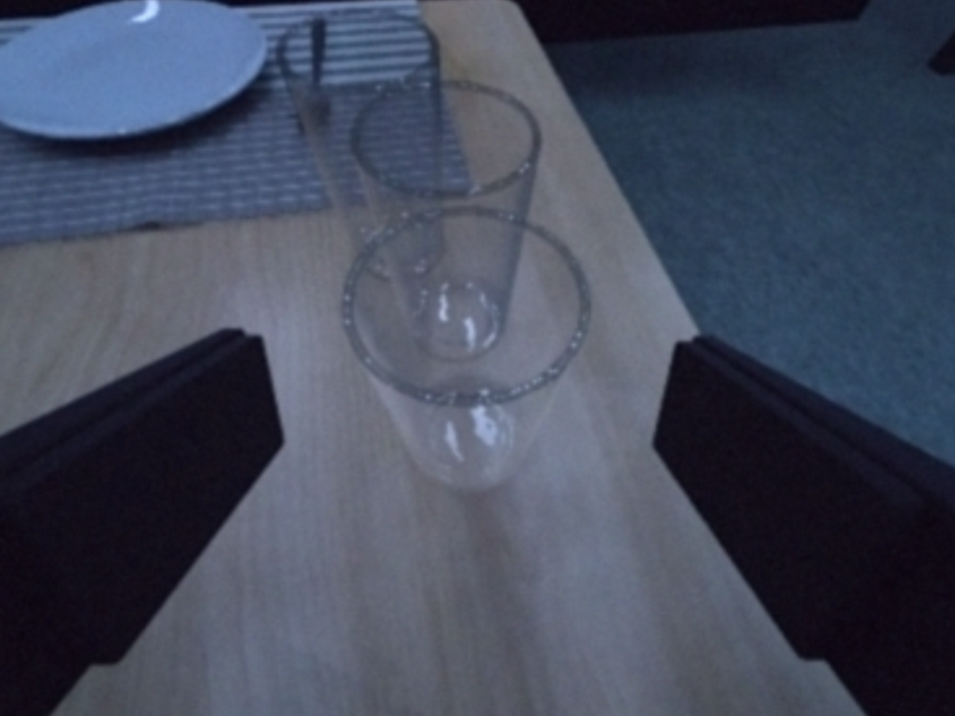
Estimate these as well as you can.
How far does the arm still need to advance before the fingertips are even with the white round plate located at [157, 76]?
Something like 33.0 cm.
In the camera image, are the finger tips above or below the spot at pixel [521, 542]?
The finger tips appear above the spot at pixel [521, 542] in the camera image.
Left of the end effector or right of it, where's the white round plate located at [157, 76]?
Pretty sure it's left.
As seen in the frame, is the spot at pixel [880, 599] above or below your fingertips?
The spot at pixel [880, 599] appears below the fingertips in the frame.
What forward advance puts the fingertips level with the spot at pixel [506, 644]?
Approx. 3.5 cm.
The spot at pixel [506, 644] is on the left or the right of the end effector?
The answer is right.
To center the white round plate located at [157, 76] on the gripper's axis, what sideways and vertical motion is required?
Move 25.1 cm left and 11.7 cm up.
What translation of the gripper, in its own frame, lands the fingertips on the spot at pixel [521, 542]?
Move the gripper 2.0 cm right, 10.7 cm down and 6.5 cm forward.
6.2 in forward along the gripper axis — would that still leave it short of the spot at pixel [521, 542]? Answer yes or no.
no
